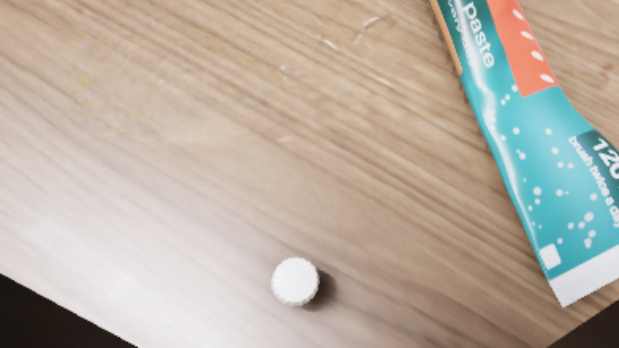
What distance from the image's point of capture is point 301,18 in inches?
8.24

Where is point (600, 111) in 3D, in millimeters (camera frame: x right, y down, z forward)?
(137, -29, 185)

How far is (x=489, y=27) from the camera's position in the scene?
177 mm

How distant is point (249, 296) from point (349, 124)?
0.08 meters

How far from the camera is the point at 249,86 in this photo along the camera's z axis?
195 mm

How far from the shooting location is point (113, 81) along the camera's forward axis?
198 millimetres

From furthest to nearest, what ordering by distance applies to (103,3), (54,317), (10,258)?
(103,3), (10,258), (54,317)

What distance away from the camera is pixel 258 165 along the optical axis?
180 mm

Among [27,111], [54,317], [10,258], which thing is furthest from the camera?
[27,111]

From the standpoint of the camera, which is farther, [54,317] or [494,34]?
[494,34]

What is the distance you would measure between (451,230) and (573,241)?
0.05 metres

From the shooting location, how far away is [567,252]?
0.15m

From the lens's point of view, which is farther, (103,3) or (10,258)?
(103,3)

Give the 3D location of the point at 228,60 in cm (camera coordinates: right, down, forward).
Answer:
(-3.4, -5.0, 20.1)

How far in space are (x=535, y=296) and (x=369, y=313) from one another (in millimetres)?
66

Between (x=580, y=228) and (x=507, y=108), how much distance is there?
5.7 centimetres

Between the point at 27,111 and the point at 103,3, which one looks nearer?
the point at 27,111

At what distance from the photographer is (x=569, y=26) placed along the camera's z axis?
20.4 centimetres

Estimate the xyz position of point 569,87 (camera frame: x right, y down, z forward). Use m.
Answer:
(0.124, -0.041, 0.190)

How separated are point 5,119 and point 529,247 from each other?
0.22 meters

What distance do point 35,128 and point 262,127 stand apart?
89 mm

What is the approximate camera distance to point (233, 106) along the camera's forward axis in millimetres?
191

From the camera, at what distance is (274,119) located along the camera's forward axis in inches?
7.42
